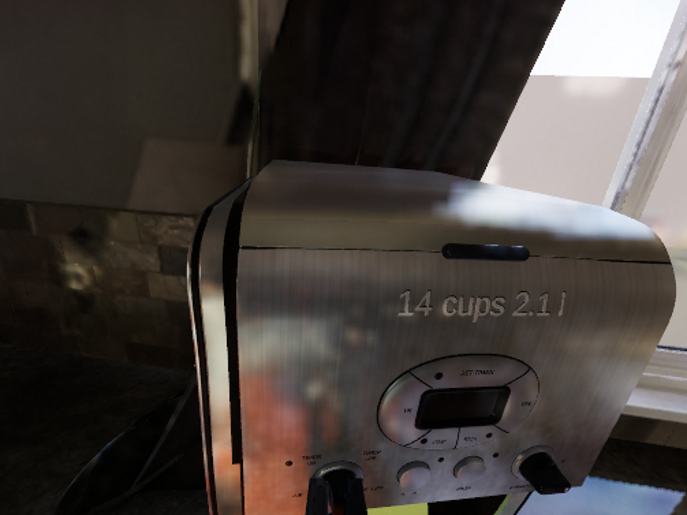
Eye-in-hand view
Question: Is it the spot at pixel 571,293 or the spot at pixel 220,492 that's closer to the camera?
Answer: the spot at pixel 571,293

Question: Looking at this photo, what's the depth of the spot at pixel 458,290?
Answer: about 8.5 centimeters

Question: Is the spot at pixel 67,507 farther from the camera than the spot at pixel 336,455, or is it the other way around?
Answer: the spot at pixel 67,507

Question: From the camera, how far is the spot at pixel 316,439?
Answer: about 9.0 centimeters

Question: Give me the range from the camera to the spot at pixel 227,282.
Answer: about 9.5 centimeters

